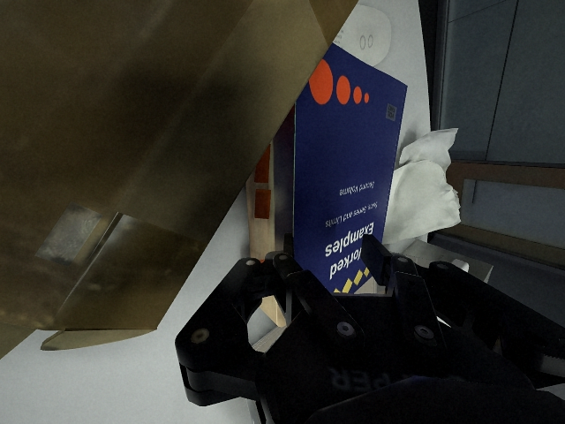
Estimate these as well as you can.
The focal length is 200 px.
Question: Is point 151,195 farther from the camera than the crumpled napkin at 435,146, or is it the other way around?
Answer: the crumpled napkin at 435,146

Question: Which is the more distant of point 275,53 and point 5,148?
Answer: point 275,53

Question: From the camera's point of view, how much farther is point 377,155 than point 350,145?
Answer: 38 millimeters

